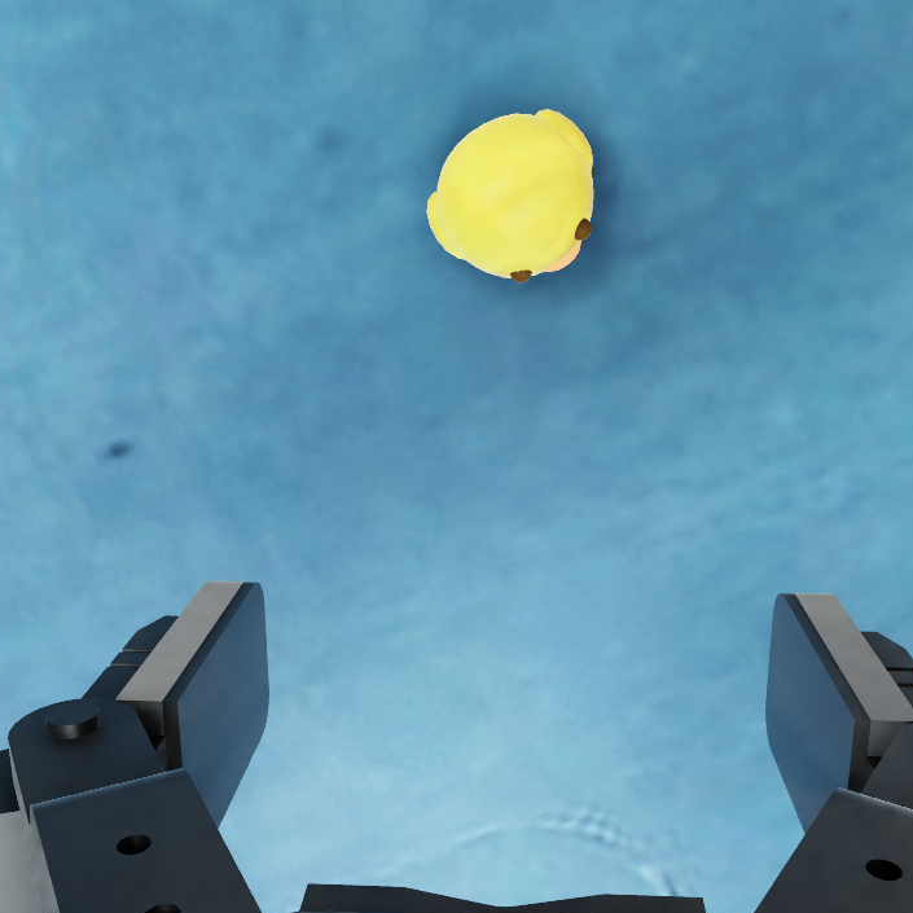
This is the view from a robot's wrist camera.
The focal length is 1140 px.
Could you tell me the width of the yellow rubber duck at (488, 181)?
about 0.03 m
